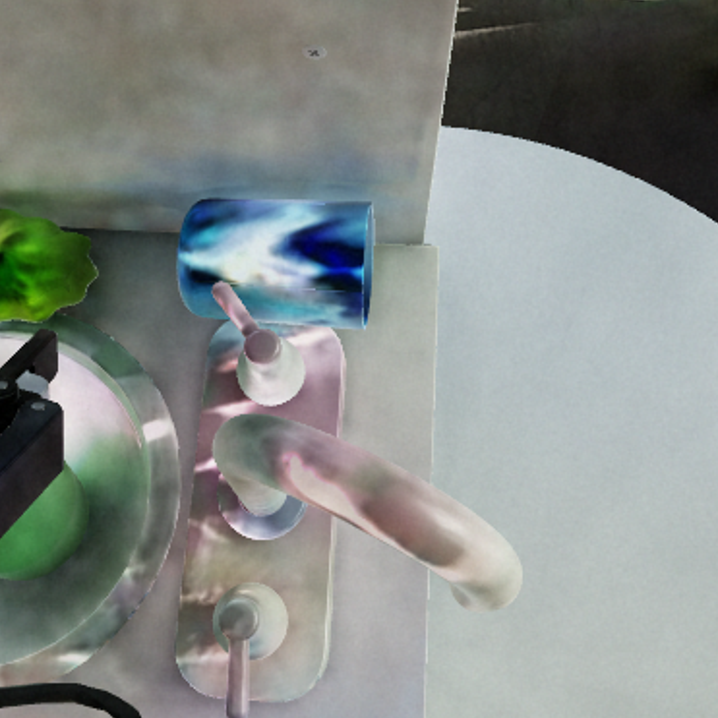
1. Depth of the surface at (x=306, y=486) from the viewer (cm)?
25.1
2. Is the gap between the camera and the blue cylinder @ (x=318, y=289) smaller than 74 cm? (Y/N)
Y.
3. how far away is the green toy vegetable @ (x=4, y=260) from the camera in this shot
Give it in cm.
40.4
